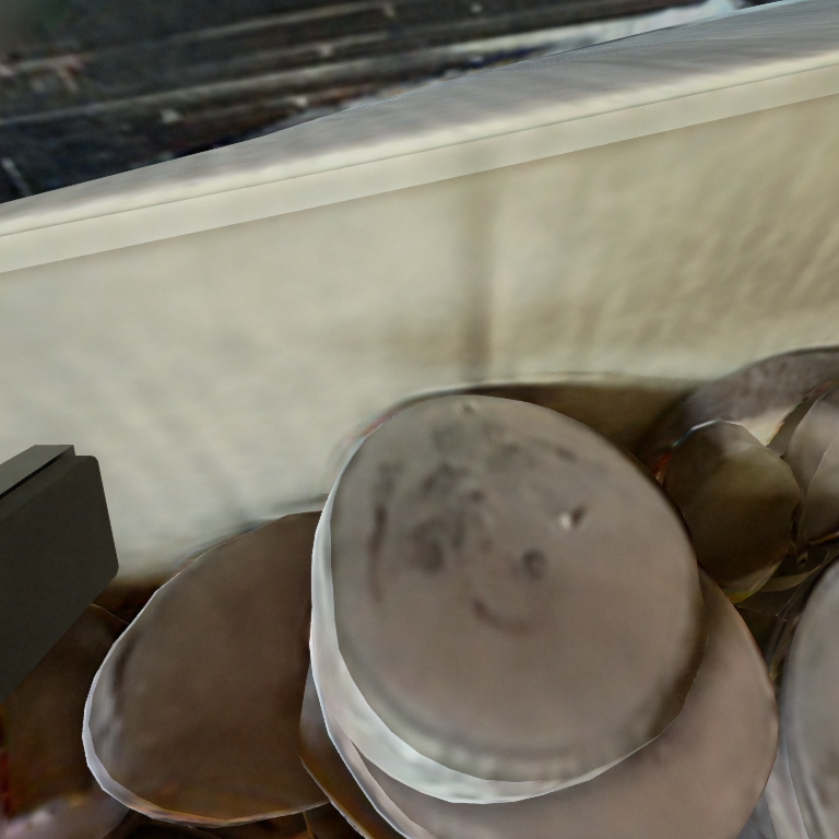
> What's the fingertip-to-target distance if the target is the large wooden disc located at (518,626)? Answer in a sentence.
Right now, the large wooden disc located at (518,626) is 3.4 cm from the gripper tips.
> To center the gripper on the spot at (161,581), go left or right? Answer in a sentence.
Horizontally, the spot at (161,581) is offset from the gripper to the left.
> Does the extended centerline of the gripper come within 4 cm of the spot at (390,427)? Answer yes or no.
Yes
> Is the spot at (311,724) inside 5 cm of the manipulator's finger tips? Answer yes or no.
No
